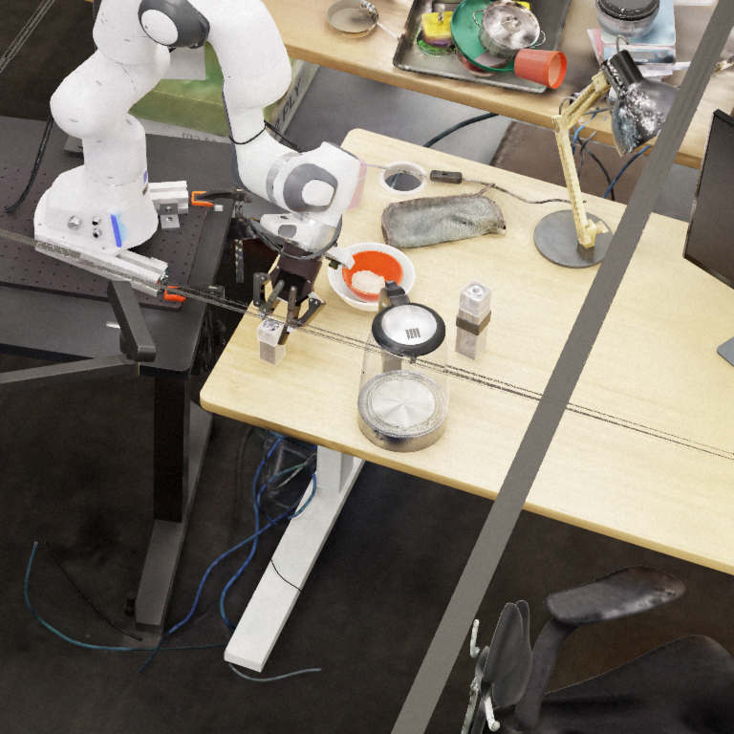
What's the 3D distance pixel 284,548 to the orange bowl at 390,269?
0.80 meters
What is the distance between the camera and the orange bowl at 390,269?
4.66 meters
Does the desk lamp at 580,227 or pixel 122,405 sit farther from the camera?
pixel 122,405
